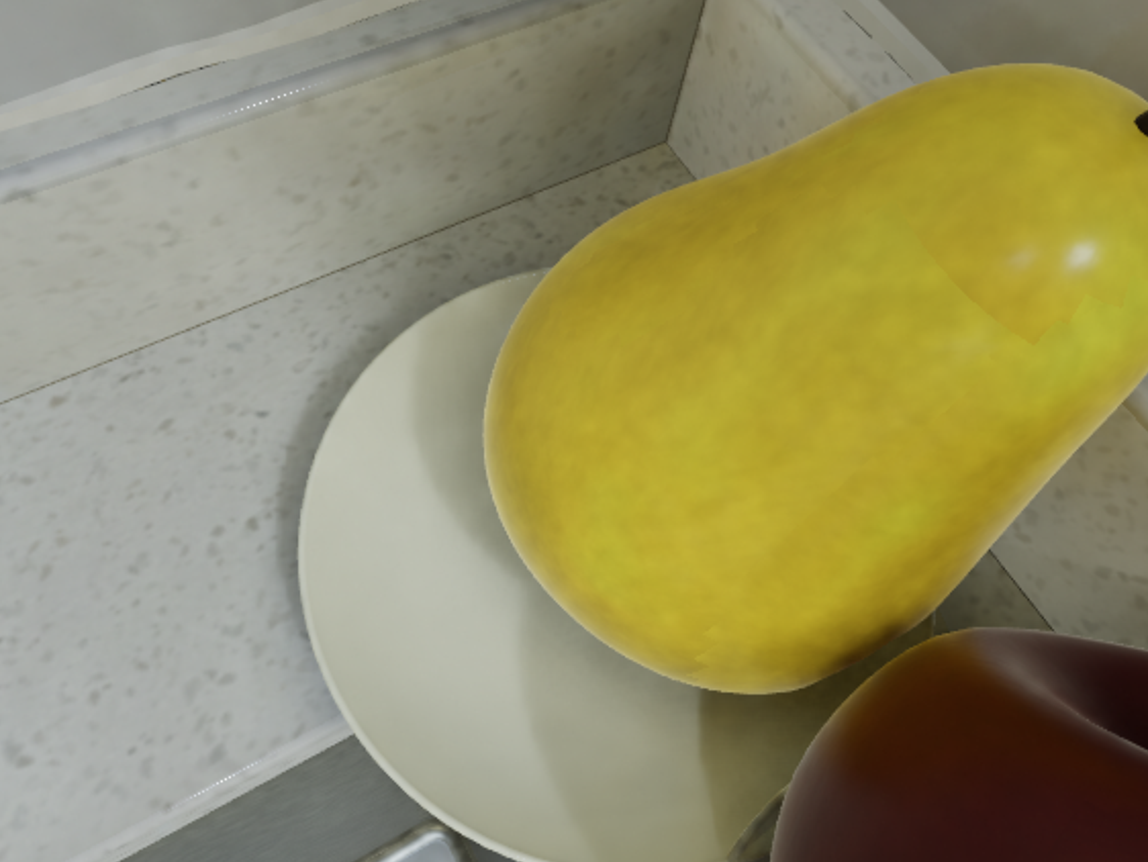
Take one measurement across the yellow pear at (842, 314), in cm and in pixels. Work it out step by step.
True span ≈ 5.2 cm
Endpoints: (773, 153), (958, 583)
Span in pixels = √((958 - 773)² + (583 - 153)²) = 468 px
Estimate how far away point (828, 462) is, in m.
0.073
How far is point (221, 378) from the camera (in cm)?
14.9
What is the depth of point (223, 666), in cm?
12.8
